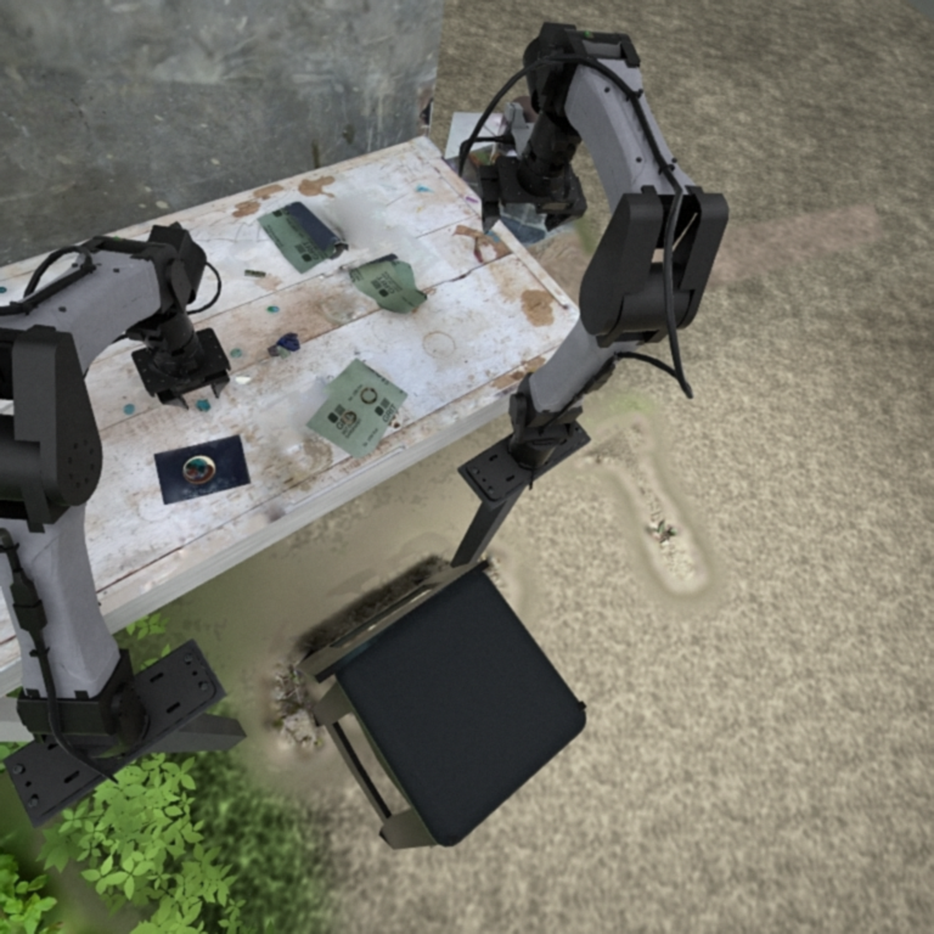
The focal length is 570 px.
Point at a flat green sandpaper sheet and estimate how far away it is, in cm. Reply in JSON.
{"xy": [348, 388], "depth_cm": 87.6}
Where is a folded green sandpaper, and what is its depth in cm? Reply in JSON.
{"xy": [296, 221], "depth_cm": 100.5}
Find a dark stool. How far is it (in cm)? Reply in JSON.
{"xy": [462, 651], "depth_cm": 90.7}
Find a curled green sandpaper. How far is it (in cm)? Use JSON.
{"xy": [398, 299], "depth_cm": 96.1}
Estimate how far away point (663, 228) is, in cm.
49.9
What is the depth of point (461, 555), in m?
1.325
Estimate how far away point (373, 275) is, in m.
0.967
